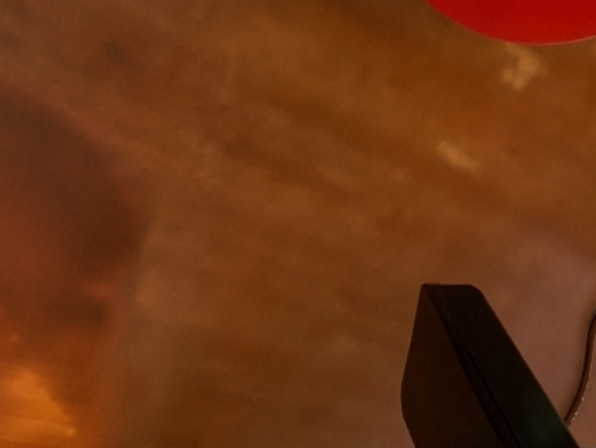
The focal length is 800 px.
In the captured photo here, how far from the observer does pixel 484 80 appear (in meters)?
0.263

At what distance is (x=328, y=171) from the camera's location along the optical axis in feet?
0.817

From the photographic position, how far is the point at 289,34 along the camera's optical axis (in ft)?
0.715

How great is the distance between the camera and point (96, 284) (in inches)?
8.87

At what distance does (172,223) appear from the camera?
0.229m

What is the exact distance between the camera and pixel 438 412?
10.3cm

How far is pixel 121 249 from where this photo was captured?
0.224m

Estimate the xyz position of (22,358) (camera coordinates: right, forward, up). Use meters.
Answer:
(-0.080, 0.225, -0.039)

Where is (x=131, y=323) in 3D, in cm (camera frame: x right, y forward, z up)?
(-5.1, 23.9, -3.0)

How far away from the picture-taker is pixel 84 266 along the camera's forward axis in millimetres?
220

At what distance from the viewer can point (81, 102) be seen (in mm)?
196

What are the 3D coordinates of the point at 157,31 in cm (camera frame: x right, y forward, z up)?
(-3.6, 19.7, 4.9)
